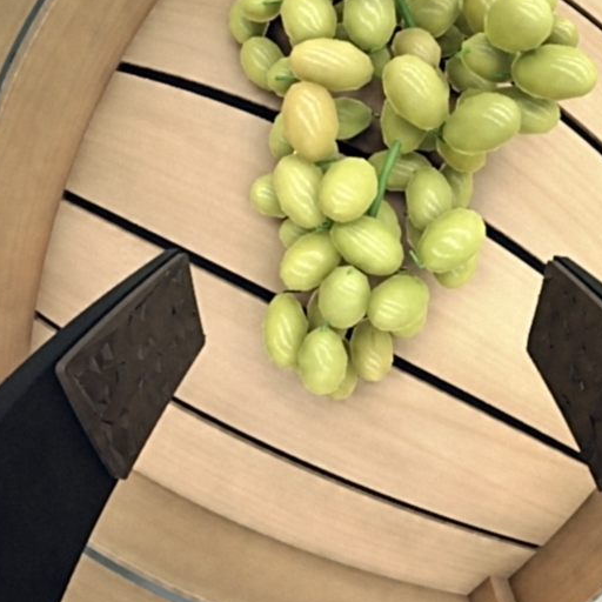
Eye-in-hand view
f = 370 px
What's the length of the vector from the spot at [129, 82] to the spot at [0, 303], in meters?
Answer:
0.130 m
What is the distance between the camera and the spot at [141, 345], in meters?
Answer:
0.063 m
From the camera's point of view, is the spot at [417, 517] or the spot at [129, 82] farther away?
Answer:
the spot at [417, 517]
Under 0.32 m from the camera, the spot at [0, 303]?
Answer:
yes
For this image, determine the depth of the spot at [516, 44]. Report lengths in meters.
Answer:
0.071 m
